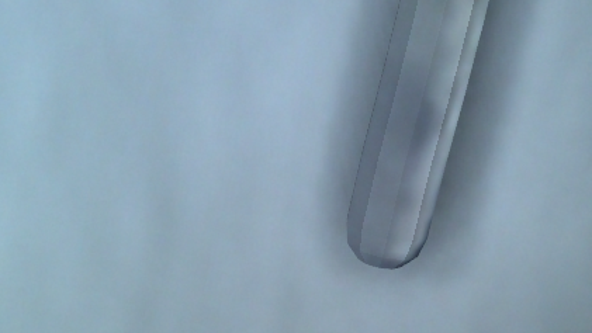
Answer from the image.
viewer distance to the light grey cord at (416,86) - 14.7cm
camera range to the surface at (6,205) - 17.5cm
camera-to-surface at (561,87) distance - 15.6cm
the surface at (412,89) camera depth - 14.7cm
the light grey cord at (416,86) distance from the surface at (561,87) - 2.4cm
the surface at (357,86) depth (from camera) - 16.1cm
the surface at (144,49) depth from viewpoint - 16.6cm
